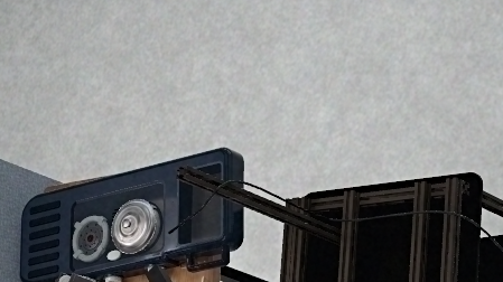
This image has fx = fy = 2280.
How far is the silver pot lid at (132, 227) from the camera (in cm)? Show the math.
True size: about 9.4 cm
Opposite edges: (121, 251), (146, 201)
Apparent size = sqrt((146 - 121)^2 + (251 - 201)^2) = 56 px
Depth = focal length * true size / apparent size = 2280 * 9.4 / 56 = 382.7 cm
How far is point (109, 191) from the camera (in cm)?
388.1
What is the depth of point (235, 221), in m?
3.728
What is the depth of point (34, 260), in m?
3.944
